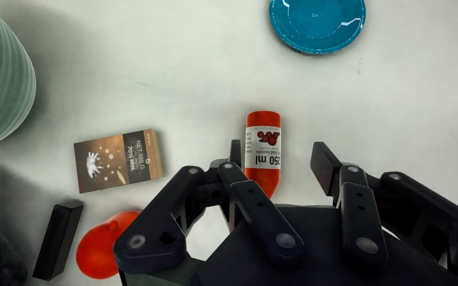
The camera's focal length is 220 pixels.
Centering the tool tip on the point at (291,137) calls for a sideways translation of 2.7 cm right.
Horizontally, the small card box at (115,160) is offset from the gripper to the left.
Aligning the TCP with the point at (374,153) requires a shift to the right.
The left/right gap between the gripper fingers and the point at (99,14) measures 18.2 cm left.
Looking through the wrist camera, the vertical separation between the gripper's forward line and the small card box at (115,160) is 2.7 cm down.
The approach depth from the fingertips to the red toy ketchup bottle at (268,176) is about 1.5 cm.
The remaining forward travel before the fingers are even with the small card box at (115,160) is 2.7 cm.
Ignoring sideways offset, the point at (374,153) is ahead of the fingertips along the gripper's axis by 6.0 cm.
